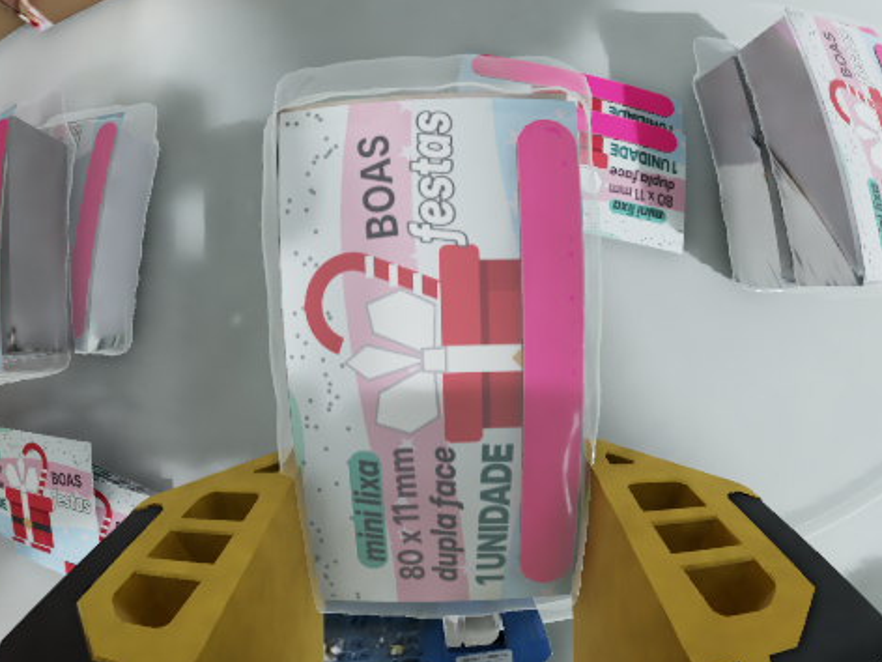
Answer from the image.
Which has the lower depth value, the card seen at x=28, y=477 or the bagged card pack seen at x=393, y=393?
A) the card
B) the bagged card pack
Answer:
B
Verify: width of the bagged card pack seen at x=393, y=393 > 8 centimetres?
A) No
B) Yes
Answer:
A
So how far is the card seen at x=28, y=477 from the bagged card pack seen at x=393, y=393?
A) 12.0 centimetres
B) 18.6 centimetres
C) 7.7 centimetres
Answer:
B
